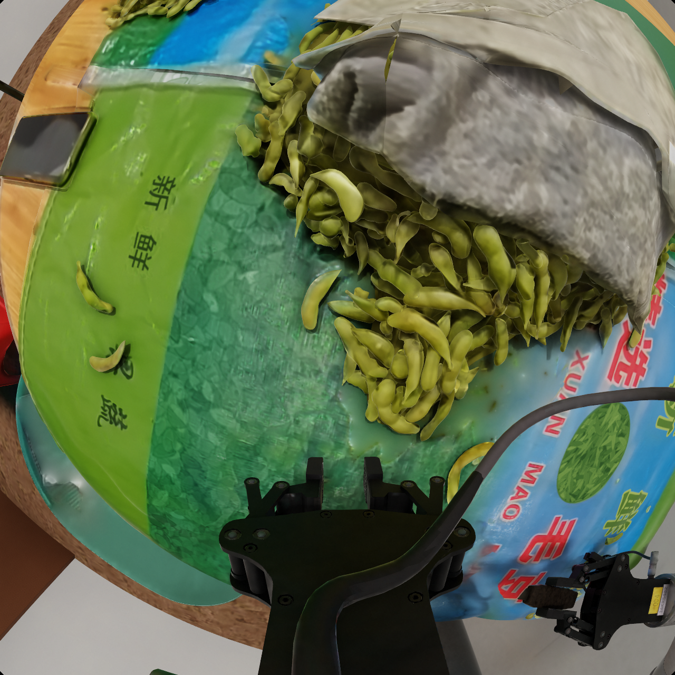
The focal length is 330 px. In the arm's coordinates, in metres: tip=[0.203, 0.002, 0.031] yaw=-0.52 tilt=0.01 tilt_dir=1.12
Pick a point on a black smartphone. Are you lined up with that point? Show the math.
Black smartphone: pixel (63, 135)
Where the gripper would land: (342, 422)
Gap right in the picture ≈ -0.277 m
Gap up in the picture ≈ 0.266 m
Picture right, in the arm's axes = (cos(yaw), sin(yaw)) = (cos(-0.52), sin(-0.52)) = (0.868, -0.497)
Picture up, in the arm's axes = (-sin(yaw), cos(yaw)) = (0.497, 0.868)
Move = gap right × picture right + gap up × picture up = -0.277 × (0.868, -0.497) + 0.266 × (0.497, 0.868) = (-0.108, 0.369) m
Goal = tip + move = (0.203, 0.002) + (-0.108, 0.369) = (0.095, 0.371) m
Distance to move = √((-0.108)² + 0.369²) = 0.384 m
Lined up (within 0.02 m)? 0.384 ≥ 0.02, so no
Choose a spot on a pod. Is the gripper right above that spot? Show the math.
Pod: pixel (100, 304)
Where the gripper would land: (342, 422)
Gap right in the picture ≈ -0.199 m
Gap up in the picture ≈ 0.091 m
Picture right, in the arm's axes = (cos(yaw), sin(yaw)) = (cos(-0.52), sin(-0.52)) = (0.868, -0.497)
Picture up, in the arm's axes = (-sin(yaw), cos(yaw)) = (0.497, 0.868)
Move = gap right × picture right + gap up × picture up = -0.199 × (0.868, -0.497) + 0.091 × (0.497, 0.868) = (-0.128, 0.178) m
Goal = tip + move = (0.203, 0.002) + (-0.128, 0.178) = (0.075, 0.180) m
Distance to move = √((-0.128)² + 0.178²) = 0.219 m
Lined up (within 0.02 m)? 0.219 ≥ 0.02, so no
